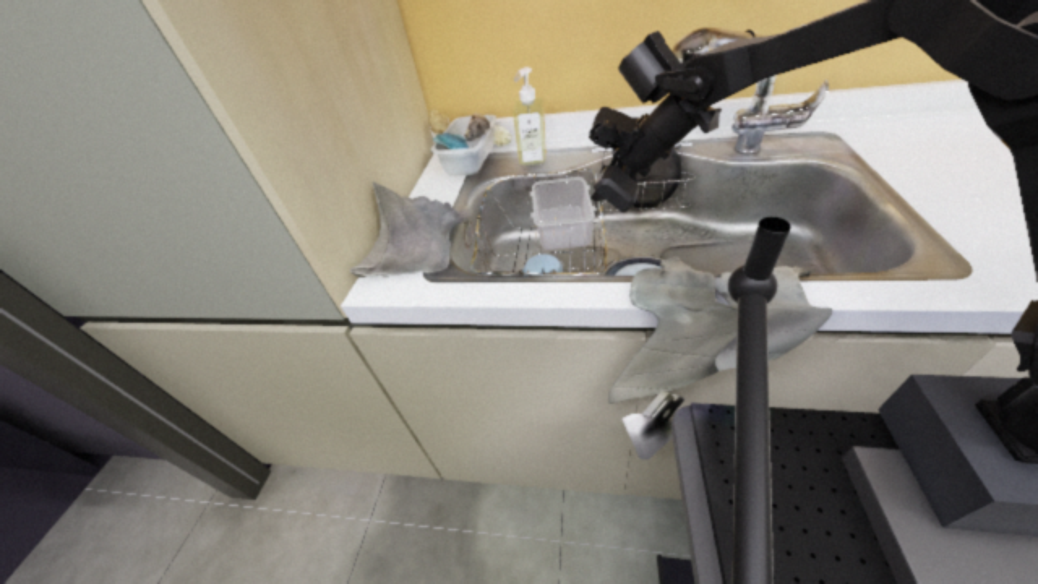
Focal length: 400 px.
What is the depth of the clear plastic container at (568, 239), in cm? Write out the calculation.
Real span ≈ 14.6 cm
Edges: (533, 217), (596, 209)
Span in pixels = √((596 − 533)² + (217 − 209)²) = 64 px
Depth = focal length × real span / span in pixels = 400 × 14.6 / 64 = 91.2 cm
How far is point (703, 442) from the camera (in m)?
0.557
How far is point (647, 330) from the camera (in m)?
0.676
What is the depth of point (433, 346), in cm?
75.1
